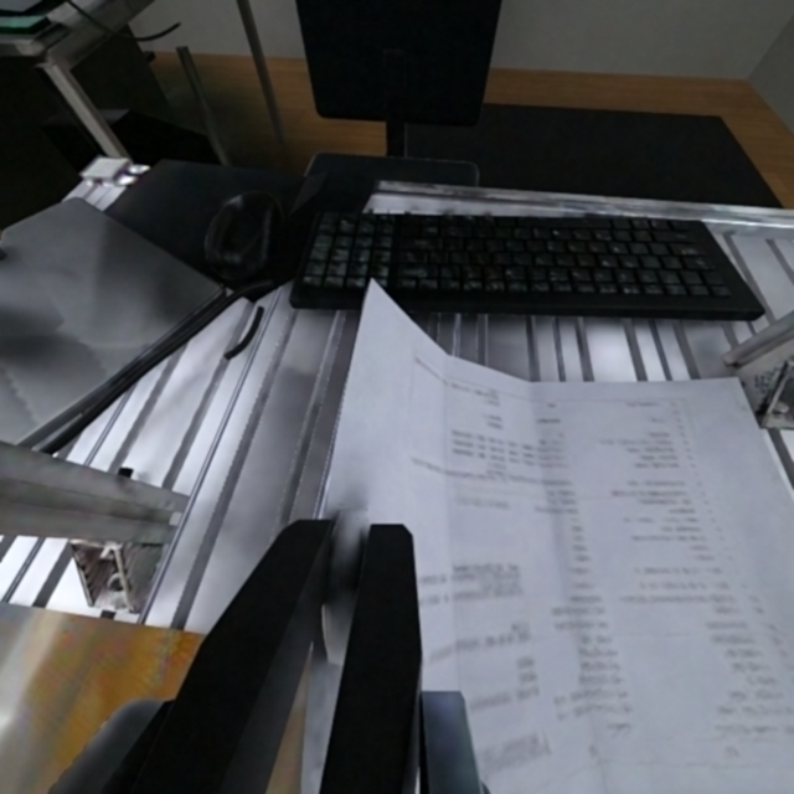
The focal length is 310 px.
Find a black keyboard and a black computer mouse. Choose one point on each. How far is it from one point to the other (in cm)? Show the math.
Black keyboard: pixel (577, 247), depth ≈ 27.3 cm
Black computer mouse: pixel (261, 216), depth ≈ 27.4 cm
Gap in the image plane ≈ 28.1 cm
Depth gap = 27.4 - 27.3 = 0.1 cm
Straight-line distance = sqrt(gap in the image plane^2 + depth gap^2) = sqrt(28.1^2 + 0.1^2) = 28.1 cm
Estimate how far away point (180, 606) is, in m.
0.173
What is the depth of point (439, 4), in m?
0.633
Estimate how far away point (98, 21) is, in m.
0.689
